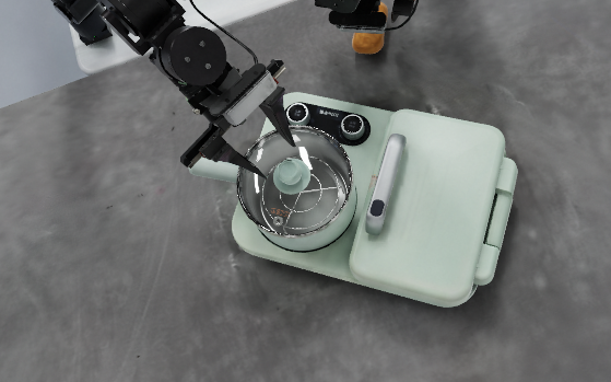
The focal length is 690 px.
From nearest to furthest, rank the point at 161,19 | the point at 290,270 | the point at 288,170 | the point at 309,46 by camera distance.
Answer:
1. the point at 161,19
2. the point at 288,170
3. the point at 290,270
4. the point at 309,46

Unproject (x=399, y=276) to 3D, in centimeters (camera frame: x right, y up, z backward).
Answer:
(12.5, -11.3, -91.7)

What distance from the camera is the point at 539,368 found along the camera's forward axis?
0.941m

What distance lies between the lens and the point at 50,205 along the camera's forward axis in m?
1.122

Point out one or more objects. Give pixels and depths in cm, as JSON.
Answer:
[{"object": "green small pot", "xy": [327, 235], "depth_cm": 93.8}, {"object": "green breakfast machine", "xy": [399, 222], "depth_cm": 93.8}]

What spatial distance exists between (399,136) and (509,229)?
222mm

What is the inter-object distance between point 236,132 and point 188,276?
0.796 ft

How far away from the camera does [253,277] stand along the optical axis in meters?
1.037

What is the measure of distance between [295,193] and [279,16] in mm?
406

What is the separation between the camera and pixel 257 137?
110.7cm

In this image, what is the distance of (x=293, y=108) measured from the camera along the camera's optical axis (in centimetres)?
103.1

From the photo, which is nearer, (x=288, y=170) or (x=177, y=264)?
(x=288, y=170)

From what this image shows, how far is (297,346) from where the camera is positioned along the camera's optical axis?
99.6 centimetres

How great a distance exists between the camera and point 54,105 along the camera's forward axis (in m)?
1.180

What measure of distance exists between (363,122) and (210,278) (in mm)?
330

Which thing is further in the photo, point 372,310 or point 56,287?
point 56,287

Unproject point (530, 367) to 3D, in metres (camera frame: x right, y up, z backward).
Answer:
(0.307, -0.240, -0.943)

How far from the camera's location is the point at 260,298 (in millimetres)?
1025
